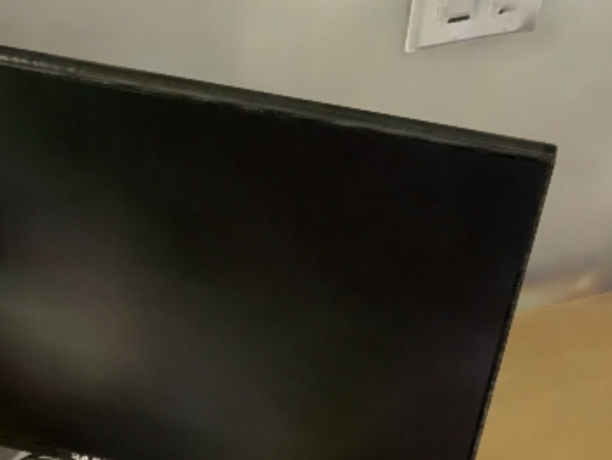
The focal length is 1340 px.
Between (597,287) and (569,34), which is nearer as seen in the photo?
(569,34)

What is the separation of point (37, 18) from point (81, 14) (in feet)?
0.103

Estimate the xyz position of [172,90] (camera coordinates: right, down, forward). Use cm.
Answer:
(-7.1, -7.4, 71.2)

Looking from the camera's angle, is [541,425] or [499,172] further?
[541,425]

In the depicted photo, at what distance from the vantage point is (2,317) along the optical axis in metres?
0.863

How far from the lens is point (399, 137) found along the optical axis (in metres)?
0.706

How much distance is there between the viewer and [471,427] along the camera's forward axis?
2.777 ft

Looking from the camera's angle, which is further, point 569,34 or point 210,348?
point 569,34

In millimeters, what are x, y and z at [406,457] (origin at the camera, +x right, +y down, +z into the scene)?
(66, 150, 879)

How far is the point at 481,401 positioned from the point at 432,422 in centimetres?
3.9

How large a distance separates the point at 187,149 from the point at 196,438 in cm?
25.4

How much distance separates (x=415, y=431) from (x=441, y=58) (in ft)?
1.235

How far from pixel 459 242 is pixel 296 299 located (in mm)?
112

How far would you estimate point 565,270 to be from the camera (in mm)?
1400

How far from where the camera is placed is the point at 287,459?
905 mm

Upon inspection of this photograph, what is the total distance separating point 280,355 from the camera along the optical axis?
0.836 m

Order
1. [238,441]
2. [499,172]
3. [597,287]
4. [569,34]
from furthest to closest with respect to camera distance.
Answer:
[597,287]
[569,34]
[238,441]
[499,172]

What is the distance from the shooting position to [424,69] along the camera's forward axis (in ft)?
3.669

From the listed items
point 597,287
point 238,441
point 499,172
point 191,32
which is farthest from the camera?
point 597,287

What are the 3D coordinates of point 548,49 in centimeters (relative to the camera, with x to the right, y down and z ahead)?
(20.7, -15.4, 114.9)

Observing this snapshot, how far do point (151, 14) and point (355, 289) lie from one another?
12.41 inches

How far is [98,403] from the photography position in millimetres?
904

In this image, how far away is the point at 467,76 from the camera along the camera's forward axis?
1141 millimetres
